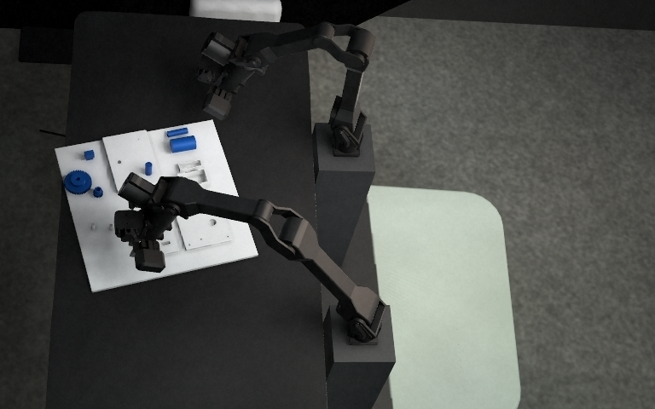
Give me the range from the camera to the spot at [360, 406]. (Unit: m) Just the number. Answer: 2.88
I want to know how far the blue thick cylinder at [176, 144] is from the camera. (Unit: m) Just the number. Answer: 2.81
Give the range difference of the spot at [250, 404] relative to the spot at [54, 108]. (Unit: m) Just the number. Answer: -1.30
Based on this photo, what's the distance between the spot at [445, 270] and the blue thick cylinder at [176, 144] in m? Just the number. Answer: 0.95
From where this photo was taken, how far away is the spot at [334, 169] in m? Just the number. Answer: 2.89
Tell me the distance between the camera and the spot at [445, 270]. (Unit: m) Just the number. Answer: 3.38
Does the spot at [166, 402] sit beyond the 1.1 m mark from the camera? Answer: yes
